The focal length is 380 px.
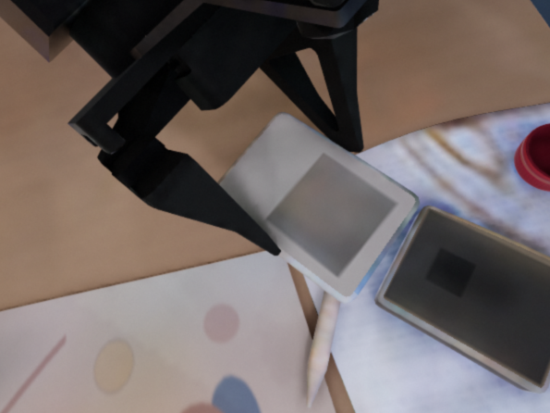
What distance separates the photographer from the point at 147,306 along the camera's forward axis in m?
0.25

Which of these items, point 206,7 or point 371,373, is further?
point 371,373

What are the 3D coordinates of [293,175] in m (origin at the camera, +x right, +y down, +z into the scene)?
(0.009, -0.016, 0.197)

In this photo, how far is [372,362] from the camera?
0.759 feet

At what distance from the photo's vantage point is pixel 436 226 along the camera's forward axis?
23.6cm

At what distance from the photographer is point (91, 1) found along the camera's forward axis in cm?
10.9

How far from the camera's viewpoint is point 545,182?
0.25 meters

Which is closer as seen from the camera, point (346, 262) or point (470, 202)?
point (346, 262)

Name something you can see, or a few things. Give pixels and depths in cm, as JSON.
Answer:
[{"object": "beige pen", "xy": [320, 337], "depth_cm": 22.7}, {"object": "small dark grey box", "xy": [469, 303], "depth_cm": 22.1}]

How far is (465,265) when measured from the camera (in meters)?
0.23

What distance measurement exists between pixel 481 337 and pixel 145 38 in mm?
218

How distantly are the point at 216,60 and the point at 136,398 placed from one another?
0.21 meters

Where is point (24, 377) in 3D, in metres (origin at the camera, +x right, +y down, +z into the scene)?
(-0.166, 0.113, 0.241)

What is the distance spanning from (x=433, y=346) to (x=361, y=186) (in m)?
0.11

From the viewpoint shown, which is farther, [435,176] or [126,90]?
[435,176]

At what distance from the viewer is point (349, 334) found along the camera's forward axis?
237 millimetres

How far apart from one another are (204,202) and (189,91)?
3.8 cm

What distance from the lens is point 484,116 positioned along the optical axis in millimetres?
281
